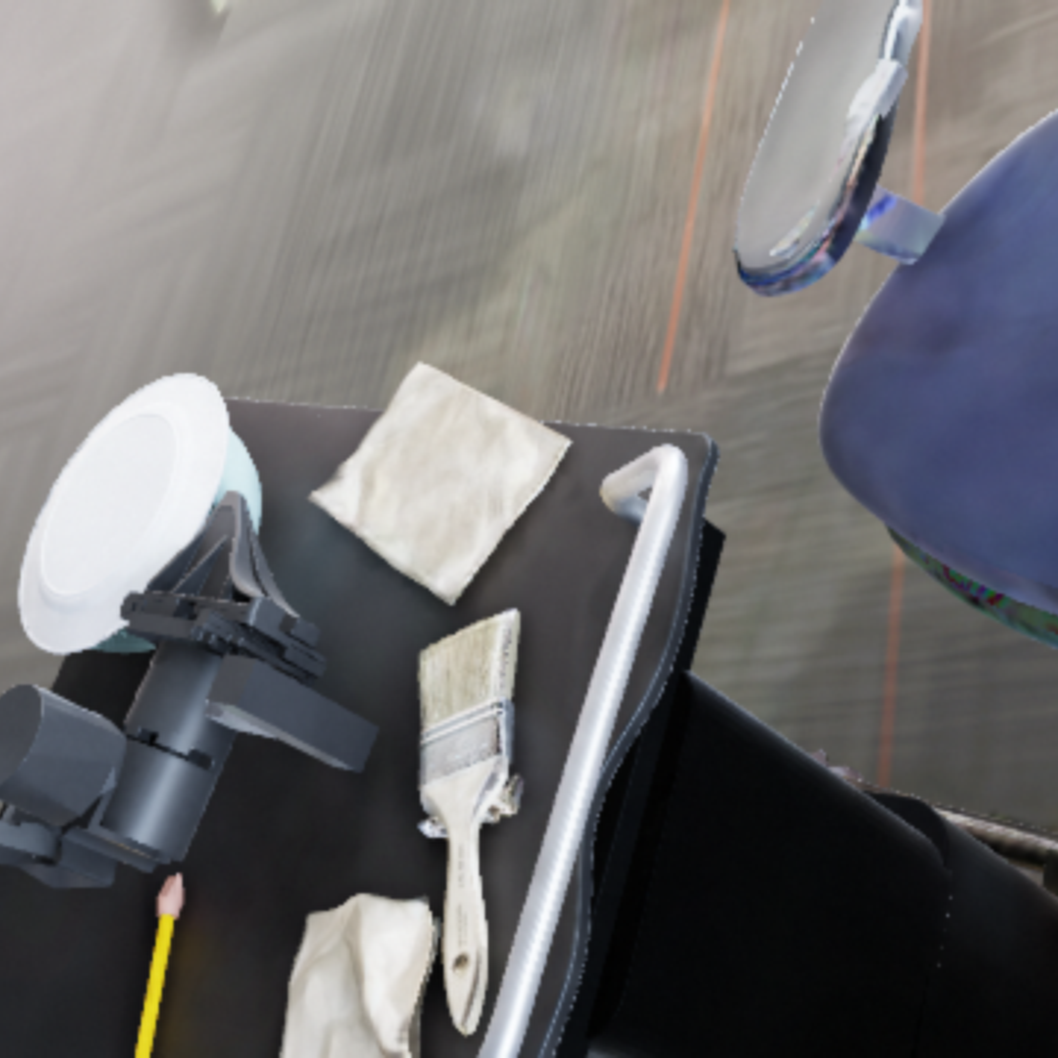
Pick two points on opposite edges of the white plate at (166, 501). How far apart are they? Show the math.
Real span ≈ 19.1 cm
Edges: (26, 631), (217, 389)
Apparent span = √((217 − 26)² + (631 − 389)²) = 308 px
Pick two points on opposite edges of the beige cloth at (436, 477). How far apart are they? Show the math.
Real span ≈ 10.8 cm
Edges: (379, 553), (496, 401)
Apparent span = √((496 − 379)² + (553 − 401)²) = 192 px
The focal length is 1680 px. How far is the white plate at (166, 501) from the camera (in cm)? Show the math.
Distance from the camera = focal length × real span / apparent span = 1680 × 19.1 / 308 = 104.2 cm
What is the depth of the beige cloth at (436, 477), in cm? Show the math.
Distance from the camera = focal length × real span / apparent span = 1680 × 10.8 / 192 = 94.5 cm
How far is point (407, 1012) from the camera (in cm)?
75.6
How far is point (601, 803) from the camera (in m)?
0.773
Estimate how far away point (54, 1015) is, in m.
0.959
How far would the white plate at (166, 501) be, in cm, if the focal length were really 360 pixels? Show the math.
Distance from the camera = focal length × real span / apparent span = 360 × 19.1 / 308 = 22.3 cm
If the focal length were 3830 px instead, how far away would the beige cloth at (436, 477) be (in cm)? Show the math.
Distance from the camera = focal length × real span / apparent span = 3830 × 10.8 / 192 = 215.4 cm
